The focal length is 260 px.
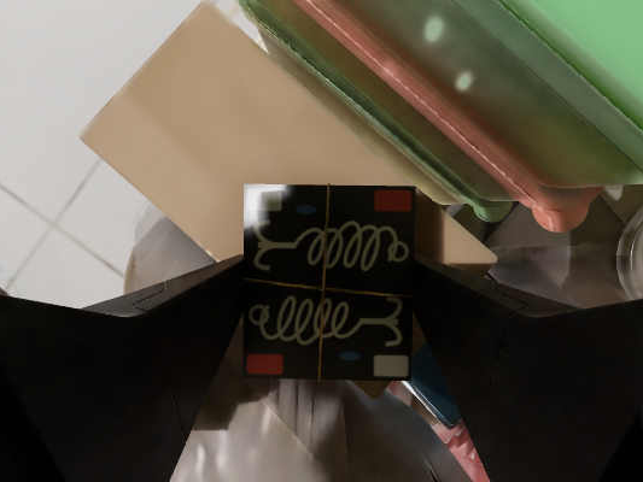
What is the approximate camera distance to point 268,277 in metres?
0.089

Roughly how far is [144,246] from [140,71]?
0.097 metres

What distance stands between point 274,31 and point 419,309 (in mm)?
160

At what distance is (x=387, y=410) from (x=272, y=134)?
0.179 metres

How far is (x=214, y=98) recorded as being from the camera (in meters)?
0.133

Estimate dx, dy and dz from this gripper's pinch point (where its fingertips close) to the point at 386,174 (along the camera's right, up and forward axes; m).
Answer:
(0.033, 0.045, 0.031)

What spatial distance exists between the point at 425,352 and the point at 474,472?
0.401ft

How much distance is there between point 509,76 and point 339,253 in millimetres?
67

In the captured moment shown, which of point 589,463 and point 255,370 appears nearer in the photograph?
point 589,463

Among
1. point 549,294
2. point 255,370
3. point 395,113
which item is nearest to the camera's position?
point 255,370

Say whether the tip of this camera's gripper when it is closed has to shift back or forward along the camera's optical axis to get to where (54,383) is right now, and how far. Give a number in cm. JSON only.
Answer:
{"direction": "back", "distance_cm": 6.7}

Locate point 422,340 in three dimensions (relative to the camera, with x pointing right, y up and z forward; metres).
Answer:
(0.053, -0.052, 0.133)

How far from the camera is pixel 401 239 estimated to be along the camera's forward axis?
8.8cm

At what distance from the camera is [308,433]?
0.389ft

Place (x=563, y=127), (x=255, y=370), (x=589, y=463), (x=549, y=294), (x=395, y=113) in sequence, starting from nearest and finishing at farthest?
(x=589, y=463), (x=563, y=127), (x=255, y=370), (x=395, y=113), (x=549, y=294)

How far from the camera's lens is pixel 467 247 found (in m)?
0.132

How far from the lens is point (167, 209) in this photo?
13.5 cm

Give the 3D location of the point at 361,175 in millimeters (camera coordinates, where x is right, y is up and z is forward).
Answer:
(21, 34, 132)

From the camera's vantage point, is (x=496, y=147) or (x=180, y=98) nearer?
(x=496, y=147)

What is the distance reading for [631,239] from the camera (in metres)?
0.097

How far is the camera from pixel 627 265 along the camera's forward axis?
0.097 metres

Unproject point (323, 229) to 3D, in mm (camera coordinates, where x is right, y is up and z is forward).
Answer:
(1, 4, 88)

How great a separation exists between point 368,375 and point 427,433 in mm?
128

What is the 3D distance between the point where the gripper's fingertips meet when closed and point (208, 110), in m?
0.103

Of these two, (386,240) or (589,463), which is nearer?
(589,463)

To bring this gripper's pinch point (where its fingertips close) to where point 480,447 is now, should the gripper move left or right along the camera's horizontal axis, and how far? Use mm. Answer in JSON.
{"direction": "right", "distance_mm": 36}

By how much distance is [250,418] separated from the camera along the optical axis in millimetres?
109
